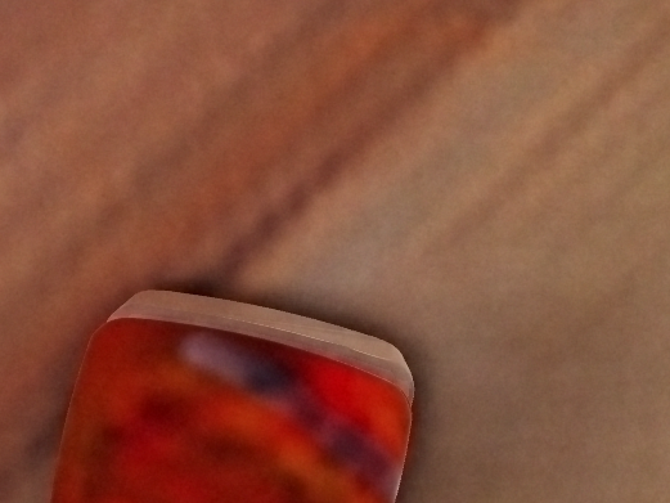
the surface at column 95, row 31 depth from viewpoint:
16cm
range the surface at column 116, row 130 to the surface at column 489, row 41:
4cm
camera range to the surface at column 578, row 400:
16cm
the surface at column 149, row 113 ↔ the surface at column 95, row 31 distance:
1cm
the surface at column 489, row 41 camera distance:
16cm
